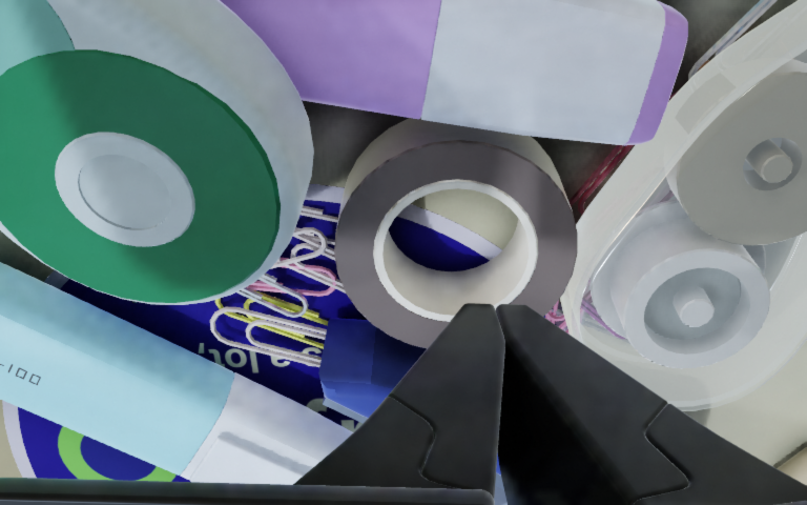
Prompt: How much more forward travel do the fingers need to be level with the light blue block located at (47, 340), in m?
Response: 0.029 m ahead.

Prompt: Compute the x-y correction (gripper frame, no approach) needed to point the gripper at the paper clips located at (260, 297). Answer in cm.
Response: Shift 4.0 cm left and 1.4 cm down.

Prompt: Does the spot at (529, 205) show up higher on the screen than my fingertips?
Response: Yes.

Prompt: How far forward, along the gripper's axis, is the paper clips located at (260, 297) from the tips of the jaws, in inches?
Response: About 1.6 in, forward only.

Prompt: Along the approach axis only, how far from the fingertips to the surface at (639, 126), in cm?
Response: Still 2.2 cm.

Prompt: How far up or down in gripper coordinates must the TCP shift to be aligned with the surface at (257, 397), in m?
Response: You'd move 0.035 m down.

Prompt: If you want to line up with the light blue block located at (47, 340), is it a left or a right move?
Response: Looks like left.

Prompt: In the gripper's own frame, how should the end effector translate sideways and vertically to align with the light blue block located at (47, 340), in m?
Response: Shift 0.077 m left and 0.017 m down.

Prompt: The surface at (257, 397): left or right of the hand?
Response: For the surface at (257, 397), it's left.

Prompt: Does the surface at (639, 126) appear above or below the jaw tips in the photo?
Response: The surface at (639, 126) appears above the jaw tips in the photo.

